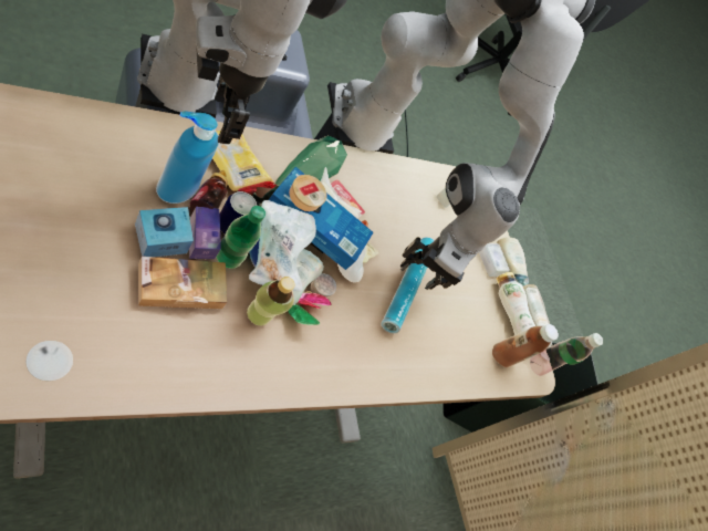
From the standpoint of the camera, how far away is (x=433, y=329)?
145.1 cm

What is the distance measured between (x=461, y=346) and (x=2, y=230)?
3.325ft

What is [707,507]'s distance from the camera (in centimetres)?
129.4

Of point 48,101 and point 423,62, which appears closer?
point 48,101

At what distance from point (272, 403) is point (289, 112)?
883 mm

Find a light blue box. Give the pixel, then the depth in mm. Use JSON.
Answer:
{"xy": [160, 241], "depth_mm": 1159}

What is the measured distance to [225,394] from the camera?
1.137 meters

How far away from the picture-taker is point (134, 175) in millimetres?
1260

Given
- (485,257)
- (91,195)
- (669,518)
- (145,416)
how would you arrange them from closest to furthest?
1. (145,416)
2. (91,195)
3. (669,518)
4. (485,257)

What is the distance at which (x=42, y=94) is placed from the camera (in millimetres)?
1246

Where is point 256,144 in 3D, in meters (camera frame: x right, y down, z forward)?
(-0.238, -0.294, 1.456)

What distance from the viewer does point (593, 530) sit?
1.541 meters

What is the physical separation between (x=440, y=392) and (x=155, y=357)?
0.639 metres

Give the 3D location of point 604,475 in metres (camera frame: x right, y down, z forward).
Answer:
(0.641, 0.536, 1.531)

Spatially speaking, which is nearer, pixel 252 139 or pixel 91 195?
pixel 91 195

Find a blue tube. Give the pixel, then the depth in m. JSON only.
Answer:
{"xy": [388, 323], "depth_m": 1.385}

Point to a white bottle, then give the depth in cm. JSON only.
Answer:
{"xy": [522, 320], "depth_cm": 153.1}

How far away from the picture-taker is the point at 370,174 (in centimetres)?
159.4

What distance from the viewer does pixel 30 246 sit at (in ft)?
3.587

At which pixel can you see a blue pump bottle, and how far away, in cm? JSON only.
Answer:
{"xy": [175, 190], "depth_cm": 122.1}

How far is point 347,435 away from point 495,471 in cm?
49.0
